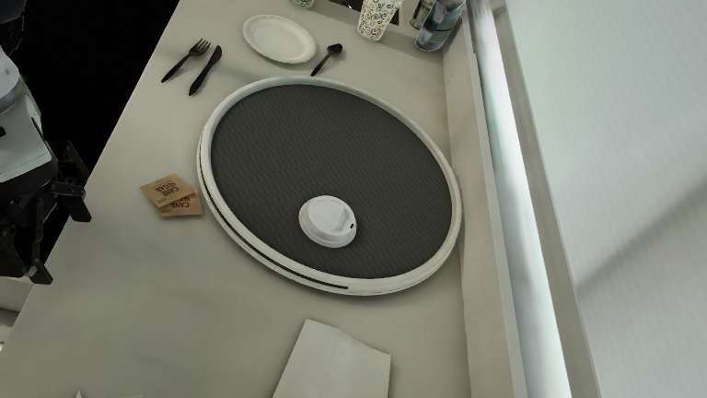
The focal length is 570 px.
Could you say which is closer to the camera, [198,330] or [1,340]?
[198,330]

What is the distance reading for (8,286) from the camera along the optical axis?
2.482 ft

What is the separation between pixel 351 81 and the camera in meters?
1.162

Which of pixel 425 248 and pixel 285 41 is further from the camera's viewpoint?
pixel 285 41

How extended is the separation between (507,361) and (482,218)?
25.4 centimetres

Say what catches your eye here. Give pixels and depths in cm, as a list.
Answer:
- white plate (277,33): 117.4 cm
- bottle (437,21): 127.2 cm
- black plastic fork (196,51): 104.8 cm
- grey round tray (309,149): 95.9 cm
- brown sugar packet (191,204): 82.7 cm

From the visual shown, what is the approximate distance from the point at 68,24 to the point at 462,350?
6.845 feet

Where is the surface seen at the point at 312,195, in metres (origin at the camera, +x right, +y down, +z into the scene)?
(-0.065, -0.005, 0.896)

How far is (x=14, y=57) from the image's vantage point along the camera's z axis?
2.020 metres

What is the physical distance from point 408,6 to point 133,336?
108.4 centimetres

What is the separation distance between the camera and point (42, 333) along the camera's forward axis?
651 mm

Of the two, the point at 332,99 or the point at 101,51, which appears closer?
the point at 332,99

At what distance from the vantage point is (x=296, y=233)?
2.749 feet

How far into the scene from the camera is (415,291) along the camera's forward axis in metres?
0.880

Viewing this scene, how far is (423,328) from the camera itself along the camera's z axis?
841mm

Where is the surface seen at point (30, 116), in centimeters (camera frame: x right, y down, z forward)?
(-27.9, -7.1, 49.0)

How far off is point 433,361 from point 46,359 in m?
0.493

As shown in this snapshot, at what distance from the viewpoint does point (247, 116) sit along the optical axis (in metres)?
0.957
